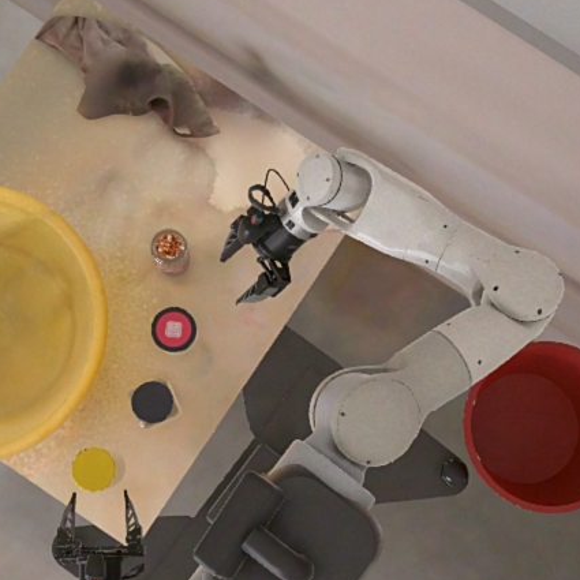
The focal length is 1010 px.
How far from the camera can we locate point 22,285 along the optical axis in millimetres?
1837

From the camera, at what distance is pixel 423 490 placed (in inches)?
96.40

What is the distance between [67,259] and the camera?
1.759 metres

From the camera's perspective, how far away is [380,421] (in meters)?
1.279

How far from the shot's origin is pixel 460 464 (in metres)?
2.412

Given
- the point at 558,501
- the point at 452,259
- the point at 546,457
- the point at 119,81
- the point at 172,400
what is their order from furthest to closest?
the point at 546,457
the point at 558,501
the point at 119,81
the point at 172,400
the point at 452,259

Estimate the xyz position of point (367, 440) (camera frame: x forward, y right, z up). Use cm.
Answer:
(127.5, 9.8, -18.9)

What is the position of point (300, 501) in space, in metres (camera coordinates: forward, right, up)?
(1.236, 0.013, -0.259)

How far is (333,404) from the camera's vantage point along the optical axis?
129.7cm

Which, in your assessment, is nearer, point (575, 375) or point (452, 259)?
point (452, 259)

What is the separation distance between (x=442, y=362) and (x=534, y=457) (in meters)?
1.308

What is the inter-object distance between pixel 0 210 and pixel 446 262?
2.626 feet

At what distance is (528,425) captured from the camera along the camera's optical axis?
253.9 cm

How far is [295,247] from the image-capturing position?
1.548 m

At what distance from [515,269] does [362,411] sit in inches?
11.73

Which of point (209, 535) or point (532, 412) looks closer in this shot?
point (209, 535)

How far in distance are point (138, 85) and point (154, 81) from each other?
0.031 m
